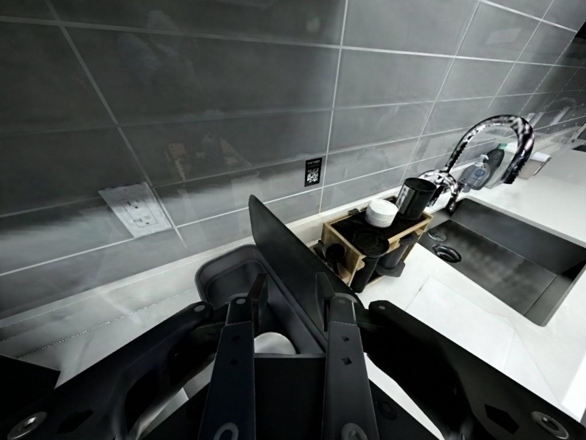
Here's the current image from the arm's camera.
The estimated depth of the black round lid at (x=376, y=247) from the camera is 14.1 inches.
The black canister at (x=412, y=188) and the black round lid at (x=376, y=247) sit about 6.3 inches from each other.
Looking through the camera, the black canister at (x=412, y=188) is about 15.3 inches away.
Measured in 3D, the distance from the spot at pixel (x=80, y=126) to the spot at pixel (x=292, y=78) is 13.4 inches.
